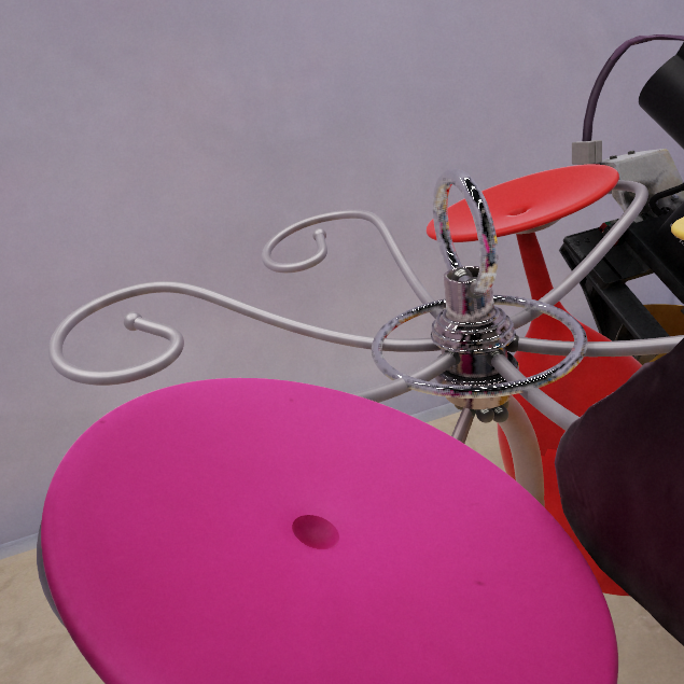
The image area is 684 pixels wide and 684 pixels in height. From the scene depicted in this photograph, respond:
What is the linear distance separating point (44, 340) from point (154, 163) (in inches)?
8.25

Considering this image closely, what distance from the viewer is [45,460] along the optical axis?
1.952ft

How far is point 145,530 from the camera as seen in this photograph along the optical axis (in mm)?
74

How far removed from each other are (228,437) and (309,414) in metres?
0.018

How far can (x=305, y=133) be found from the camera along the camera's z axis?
574 mm

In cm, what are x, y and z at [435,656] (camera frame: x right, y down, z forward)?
(1.0, 3.4, 7.0)

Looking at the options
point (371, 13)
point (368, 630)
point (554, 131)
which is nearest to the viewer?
point (368, 630)

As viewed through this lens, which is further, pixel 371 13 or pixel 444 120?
pixel 444 120

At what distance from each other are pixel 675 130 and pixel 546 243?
328mm

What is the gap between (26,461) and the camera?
0.587 meters

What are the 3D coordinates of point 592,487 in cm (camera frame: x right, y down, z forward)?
(3.5, 2.0, 9.1)

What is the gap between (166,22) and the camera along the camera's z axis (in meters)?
0.485

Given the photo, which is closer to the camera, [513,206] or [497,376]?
[497,376]

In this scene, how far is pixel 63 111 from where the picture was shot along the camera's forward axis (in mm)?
479

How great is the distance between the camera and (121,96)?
49.4 cm

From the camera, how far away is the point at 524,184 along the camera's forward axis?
272 millimetres

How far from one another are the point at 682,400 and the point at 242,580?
0.055 metres

